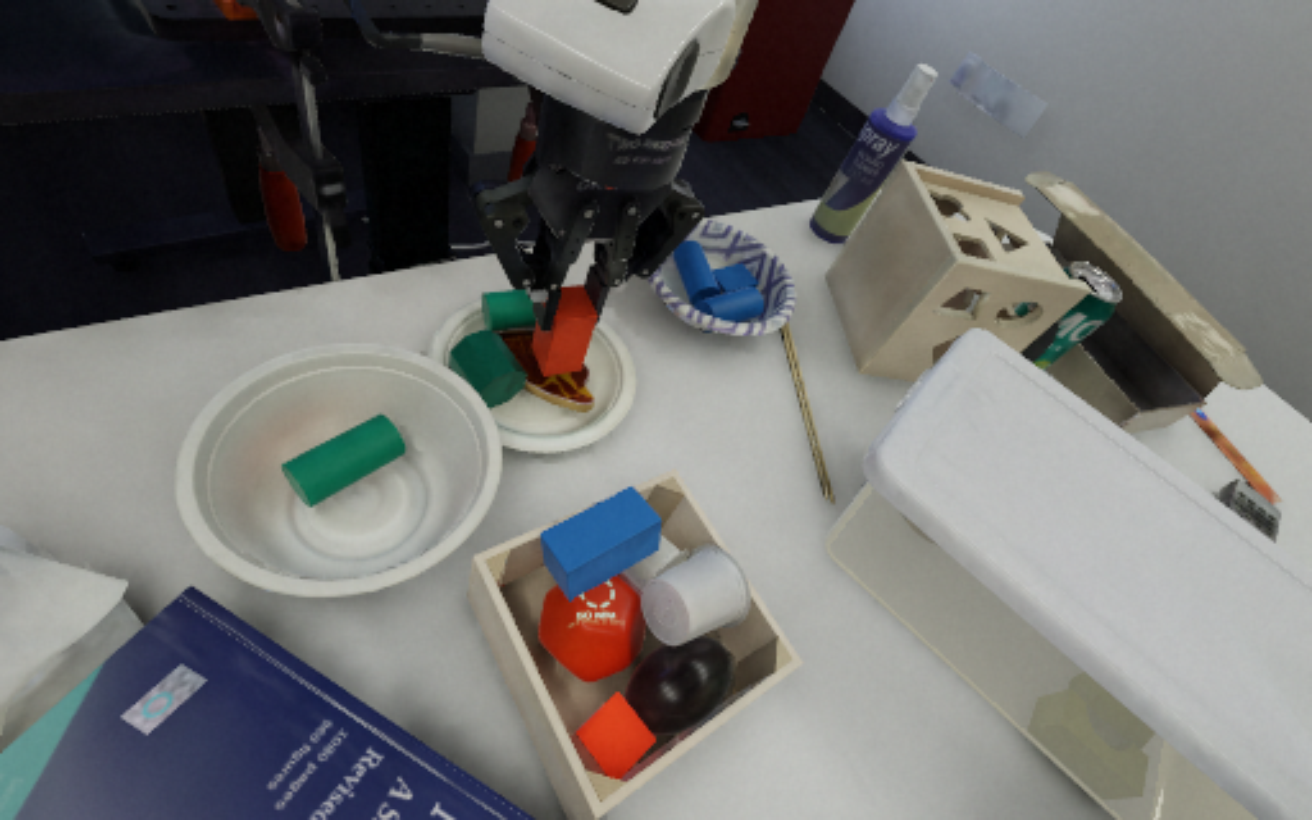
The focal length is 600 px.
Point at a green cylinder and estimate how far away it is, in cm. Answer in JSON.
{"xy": [342, 454], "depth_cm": 34.4}
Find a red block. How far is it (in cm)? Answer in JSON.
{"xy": [570, 342], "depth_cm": 40.5}
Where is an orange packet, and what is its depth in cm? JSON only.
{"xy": [1208, 424], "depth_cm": 70.2}
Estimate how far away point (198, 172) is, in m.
1.476
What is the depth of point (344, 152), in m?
1.674
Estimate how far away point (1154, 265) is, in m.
0.606
